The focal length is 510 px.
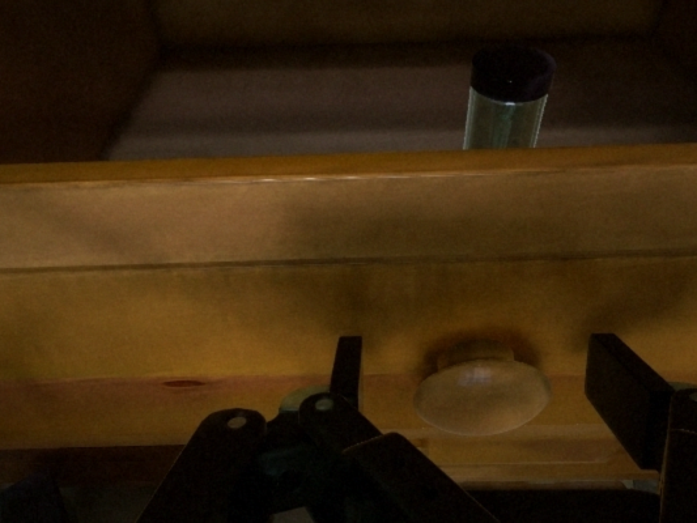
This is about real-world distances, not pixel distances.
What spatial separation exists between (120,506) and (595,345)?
34.31 inches

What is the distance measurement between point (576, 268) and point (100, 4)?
1.319ft

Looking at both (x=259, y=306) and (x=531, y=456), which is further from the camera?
(x=531, y=456)

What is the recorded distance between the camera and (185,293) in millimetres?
155

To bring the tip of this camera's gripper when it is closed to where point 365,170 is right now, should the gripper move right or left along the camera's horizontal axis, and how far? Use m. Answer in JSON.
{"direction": "left", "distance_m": 0.036}

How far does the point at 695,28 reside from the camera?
41.2cm

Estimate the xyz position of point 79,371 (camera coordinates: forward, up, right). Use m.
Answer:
(0.188, -0.039, -0.096)

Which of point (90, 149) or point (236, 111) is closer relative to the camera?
point (90, 149)

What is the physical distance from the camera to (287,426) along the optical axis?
0.117 metres

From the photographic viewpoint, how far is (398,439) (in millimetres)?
94

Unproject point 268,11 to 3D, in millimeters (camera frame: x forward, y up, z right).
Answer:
(476, 230, -73)

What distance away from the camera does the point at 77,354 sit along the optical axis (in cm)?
18.0

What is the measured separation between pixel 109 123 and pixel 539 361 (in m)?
0.363

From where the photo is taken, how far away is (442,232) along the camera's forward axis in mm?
139

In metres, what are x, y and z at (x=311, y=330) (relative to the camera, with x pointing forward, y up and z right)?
(0.167, -0.022, -0.012)

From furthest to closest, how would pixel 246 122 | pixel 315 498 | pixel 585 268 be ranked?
pixel 246 122 → pixel 585 268 → pixel 315 498

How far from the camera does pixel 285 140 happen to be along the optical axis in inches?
15.22

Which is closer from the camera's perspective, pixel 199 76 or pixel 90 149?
pixel 90 149

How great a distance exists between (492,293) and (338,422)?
6.9 cm

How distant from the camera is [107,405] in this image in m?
0.206

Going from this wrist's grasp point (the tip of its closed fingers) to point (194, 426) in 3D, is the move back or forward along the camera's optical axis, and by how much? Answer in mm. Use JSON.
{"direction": "forward", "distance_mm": 53}

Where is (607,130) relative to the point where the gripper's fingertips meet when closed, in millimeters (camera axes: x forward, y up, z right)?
(207, 128, 153)

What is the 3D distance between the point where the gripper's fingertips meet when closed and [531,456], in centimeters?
54.5

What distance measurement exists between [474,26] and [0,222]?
1.480 feet

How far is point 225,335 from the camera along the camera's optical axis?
0.170 metres

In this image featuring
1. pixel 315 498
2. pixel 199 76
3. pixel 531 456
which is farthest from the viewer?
pixel 531 456

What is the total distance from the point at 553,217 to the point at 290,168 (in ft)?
0.233
